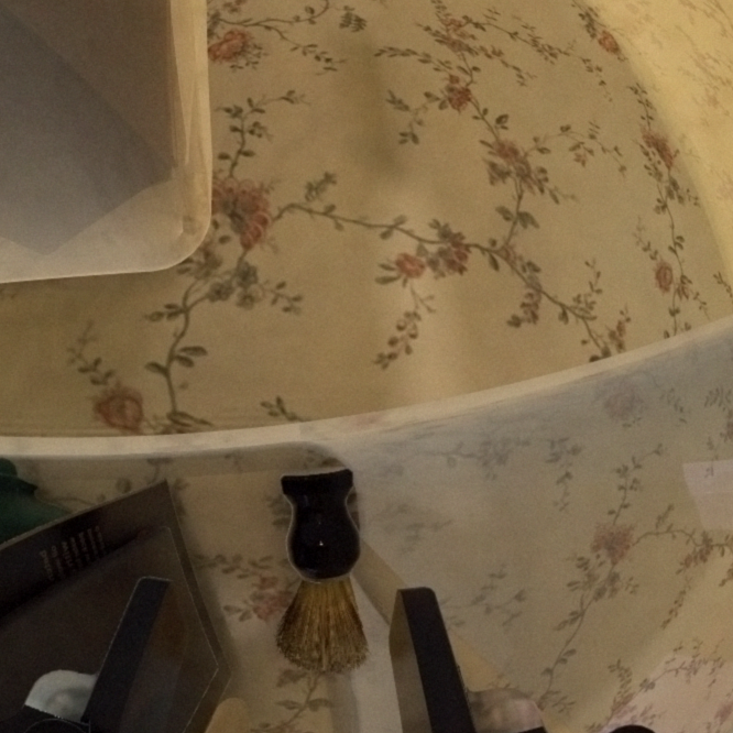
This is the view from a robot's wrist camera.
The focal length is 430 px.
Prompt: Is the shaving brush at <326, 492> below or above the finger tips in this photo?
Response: Above.

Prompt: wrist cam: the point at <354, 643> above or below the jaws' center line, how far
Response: Down 104 millimeters.

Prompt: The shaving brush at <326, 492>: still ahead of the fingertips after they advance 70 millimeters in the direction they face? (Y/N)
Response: Y.

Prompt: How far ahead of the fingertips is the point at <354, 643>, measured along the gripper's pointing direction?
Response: About 59 millimeters.

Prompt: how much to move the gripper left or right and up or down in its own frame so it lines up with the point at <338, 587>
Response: Right 18 millimeters, down 86 millimeters.

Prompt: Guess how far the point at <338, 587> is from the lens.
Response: About 175 millimeters.

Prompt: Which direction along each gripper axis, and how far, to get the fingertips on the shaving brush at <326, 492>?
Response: Right 12 millimeters, down 40 millimeters, forward 101 millimeters.

